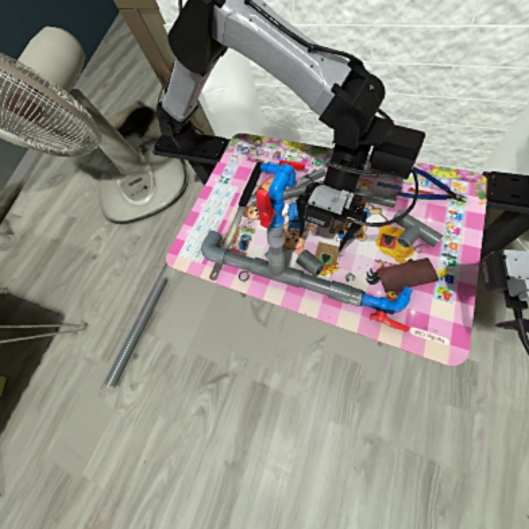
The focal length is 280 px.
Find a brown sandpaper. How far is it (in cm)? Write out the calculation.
Location: (424, 271)
Endpoints: (380, 281), (434, 268)
Size in pixels = sqrt((434 - 380)**2 + (281 - 268)**2) = 56 px
True size ~ 9.8 cm
Depth = focal length * true size / size in pixels = 280 * 9.8 / 56 = 49.0 cm
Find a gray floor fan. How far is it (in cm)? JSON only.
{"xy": [43, 57], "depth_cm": 71.1}
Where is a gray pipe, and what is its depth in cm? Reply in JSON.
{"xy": [126, 348], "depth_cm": 79.8}
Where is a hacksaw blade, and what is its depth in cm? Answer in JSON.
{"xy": [238, 216], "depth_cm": 62.3}
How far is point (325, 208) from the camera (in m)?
0.41
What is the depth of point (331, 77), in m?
0.35
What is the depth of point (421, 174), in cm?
59.5
